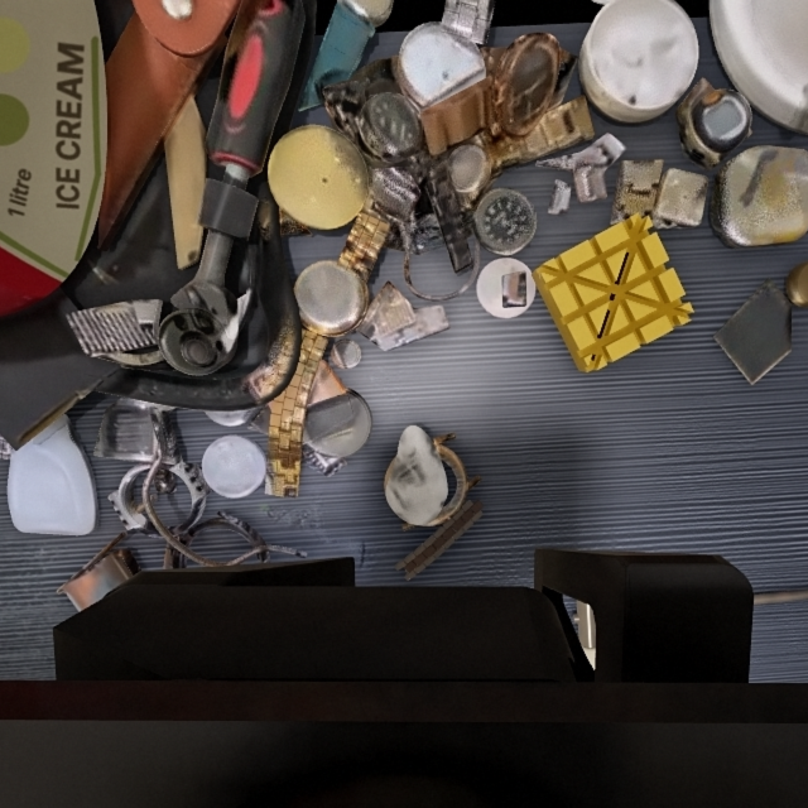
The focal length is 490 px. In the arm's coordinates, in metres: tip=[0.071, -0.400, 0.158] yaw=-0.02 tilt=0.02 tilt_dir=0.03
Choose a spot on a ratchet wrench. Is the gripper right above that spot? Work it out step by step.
Ratchet wrench: at (201, 309)
Spot straight below the gripper: (447, 497)
Offset right in the image ≈ -0.095 m
Offset up in the image ≈ 0.085 m
Image right, in the arm's axes = (cos(yaw), sin(yaw)) = (cos(-0.02), sin(-0.02)) = (1.000, -0.020)
Image up, in the arm's axes = (-sin(yaw), cos(yaw)) = (0.020, 1.000)
Move = offset right × image right + offset up × image up = -0.095 × (1.000, -0.020) + 0.085 × (0.020, 1.000) = (-0.093, 0.087) m
Goal = tip + move = (0.071, -0.400) + (-0.093, 0.087) = (-0.022, -0.313) m
Distance to move = √((-0.093)² + 0.087²) = 0.127 m
Lined up (within 0.02 m)? 0.127 ≥ 0.02, so no
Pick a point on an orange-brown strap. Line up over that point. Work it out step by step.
Orange-brown strap: at (181, 32)
Spot straight below the gripper: (447, 497)
Offset right in the image ≈ -0.098 m
Offset up in the image ≈ 0.186 m
Image right, in the arm's axes = (cos(yaw), sin(yaw)) = (cos(-0.02), sin(-0.02)) = (1.000, -0.020)
Image up, in the arm's axes = (-sin(yaw), cos(yaw)) = (0.020, 1.000)
Move = offset right × image right + offset up × image up = -0.098 × (1.000, -0.020) + 0.186 × (0.020, 1.000) = (-0.094, 0.188) m
Goal = tip + move = (0.071, -0.400) + (-0.094, 0.188) = (-0.023, -0.212) m
Distance to move = √((-0.094)² + 0.188²) = 0.210 m
Lined up to begin with (within 0.02 m)? 0.210 ≥ 0.02, so no
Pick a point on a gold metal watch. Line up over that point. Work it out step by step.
Gold metal watch: at (346, 299)
Spot straight below the gripper: (447, 497)
Offset right in the image ≈ -0.043 m
Offset up in the image ≈ 0.091 m
Image right, in the arm's axes = (cos(yaw), sin(yaw)) = (cos(-0.02), sin(-0.02)) = (1.000, -0.020)
Image up, in the arm's axes = (-sin(yaw), cos(yaw)) = (0.020, 1.000)
Move = offset right × image right + offset up × image up = -0.043 × (1.000, -0.020) + 0.091 × (0.020, 1.000) = (-0.041, 0.092) m
Goal = tip + move = (0.071, -0.400) + (-0.041, 0.092) = (0.030, -0.308) m
Distance to move = √((-0.041)² + 0.092²) = 0.101 m
Lined up to begin with (within 0.02 m)? 0.101 ≥ 0.02, so no
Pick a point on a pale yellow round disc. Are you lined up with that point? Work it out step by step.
Pale yellow round disc: at (316, 173)
Spot straight below the gripper: (447, 497)
Offset right in the image ≈ -0.053 m
Offset up in the image ≈ 0.142 m
Image right, in the arm's axes = (cos(yaw), sin(yaw)) = (cos(-0.02), sin(-0.02)) = (1.000, -0.020)
Image up, in the arm's axes = (-sin(yaw), cos(yaw)) = (0.020, 1.000)
Move = offset right × image right + offset up × image up = -0.053 × (1.000, -0.020) + 0.142 × (0.020, 1.000) = (-0.050, 0.143) m
Goal = tip + move = (0.071, -0.400) + (-0.050, 0.143) = (0.021, -0.257) m
Distance to move = √((-0.050)² + 0.143²) = 0.151 m
Lined up (within 0.02 m)? 0.151 ≥ 0.02, so no
